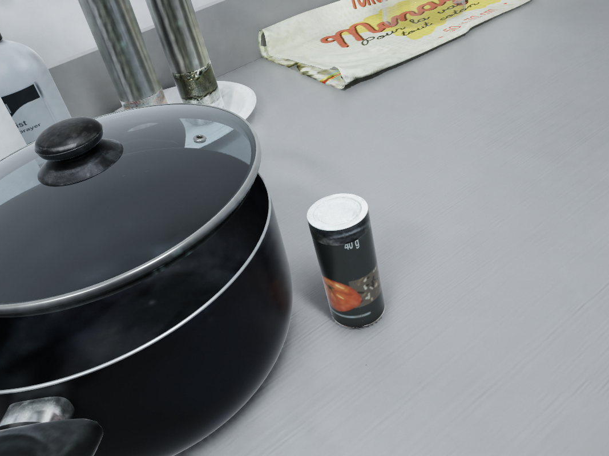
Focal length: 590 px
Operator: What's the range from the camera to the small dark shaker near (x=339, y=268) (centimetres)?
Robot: approximately 38.6cm
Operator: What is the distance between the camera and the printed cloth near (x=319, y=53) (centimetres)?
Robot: approximately 87.6cm
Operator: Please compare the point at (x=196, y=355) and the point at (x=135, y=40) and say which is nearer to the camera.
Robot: the point at (x=196, y=355)
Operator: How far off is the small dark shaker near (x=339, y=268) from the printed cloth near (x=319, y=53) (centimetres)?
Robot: approximately 56.9cm
